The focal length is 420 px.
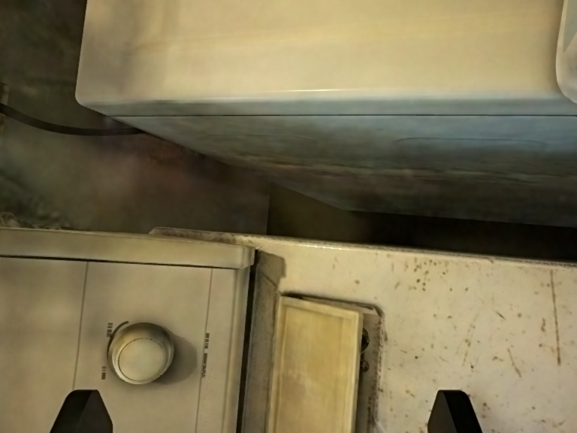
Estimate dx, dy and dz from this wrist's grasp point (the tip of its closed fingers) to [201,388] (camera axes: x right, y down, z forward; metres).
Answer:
(-0.061, 0.088, 0.198)

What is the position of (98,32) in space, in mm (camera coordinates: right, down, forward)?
(-163, -158, 360)

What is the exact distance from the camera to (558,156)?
0.369 metres

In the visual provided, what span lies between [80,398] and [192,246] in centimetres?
21.7

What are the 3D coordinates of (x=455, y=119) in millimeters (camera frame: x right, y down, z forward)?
(118, -69, 296)

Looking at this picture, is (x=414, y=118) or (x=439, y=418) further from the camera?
(x=414, y=118)

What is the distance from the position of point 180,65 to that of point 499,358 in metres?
0.329

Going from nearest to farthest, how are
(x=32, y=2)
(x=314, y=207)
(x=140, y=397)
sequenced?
(x=140, y=397), (x=32, y=2), (x=314, y=207)

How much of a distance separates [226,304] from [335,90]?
0.584 ft

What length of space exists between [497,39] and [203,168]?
0.849 meters

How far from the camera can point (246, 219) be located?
4.166 feet

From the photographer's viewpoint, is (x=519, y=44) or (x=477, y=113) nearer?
(x=519, y=44)

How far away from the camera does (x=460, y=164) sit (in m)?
0.452

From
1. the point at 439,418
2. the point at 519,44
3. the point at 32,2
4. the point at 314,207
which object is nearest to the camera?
the point at 439,418

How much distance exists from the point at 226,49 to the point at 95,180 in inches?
19.70

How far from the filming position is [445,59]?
257mm

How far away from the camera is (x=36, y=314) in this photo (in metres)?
0.281

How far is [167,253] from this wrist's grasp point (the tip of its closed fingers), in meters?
0.206

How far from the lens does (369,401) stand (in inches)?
13.65

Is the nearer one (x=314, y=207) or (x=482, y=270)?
(x=482, y=270)

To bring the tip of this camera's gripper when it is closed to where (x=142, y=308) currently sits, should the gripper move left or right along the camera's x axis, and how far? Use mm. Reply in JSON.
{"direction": "left", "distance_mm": 101}

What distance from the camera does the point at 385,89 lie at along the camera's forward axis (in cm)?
26.9

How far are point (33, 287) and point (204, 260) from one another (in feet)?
0.375

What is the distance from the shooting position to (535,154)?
1.232 feet

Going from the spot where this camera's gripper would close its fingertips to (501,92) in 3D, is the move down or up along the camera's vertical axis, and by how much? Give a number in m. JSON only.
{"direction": "up", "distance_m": 0.115}

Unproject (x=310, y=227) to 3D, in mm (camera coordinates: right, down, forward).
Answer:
(72, 35, 1359)

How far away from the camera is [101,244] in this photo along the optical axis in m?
0.292
